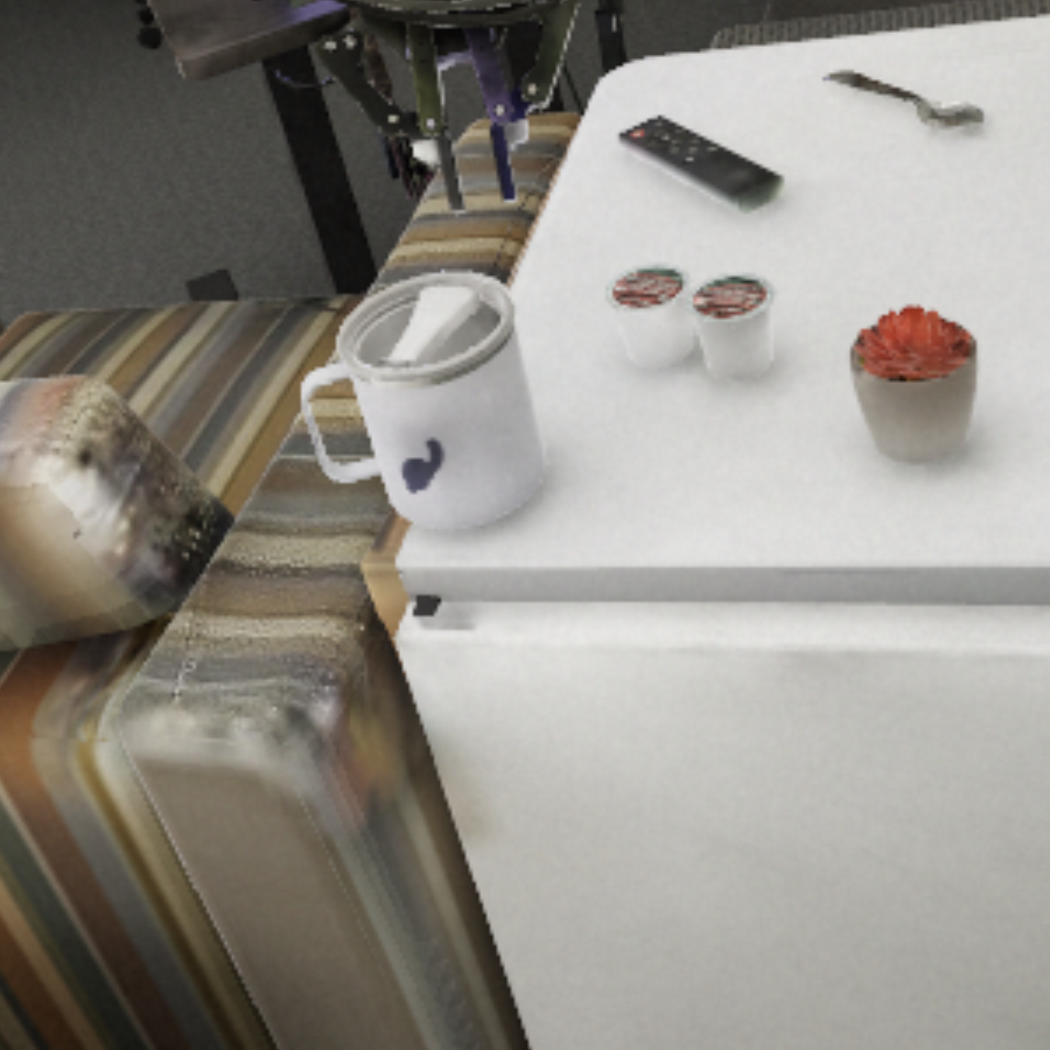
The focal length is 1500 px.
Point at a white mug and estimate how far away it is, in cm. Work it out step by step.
Location: (425, 435)
Edges: (320, 461), (538, 417)
Span in the image = sqrt((538 - 320)^2 + (461 - 417)^2) = 222 px
True span: about 11.9 cm
Depth = focal length * true span / span in the image = 1500 * 11.9 / 222 = 80.4 cm
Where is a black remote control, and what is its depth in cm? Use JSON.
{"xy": [722, 176], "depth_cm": 101.0}
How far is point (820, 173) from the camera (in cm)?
101.7
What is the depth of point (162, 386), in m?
1.45
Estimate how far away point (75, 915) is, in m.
0.92
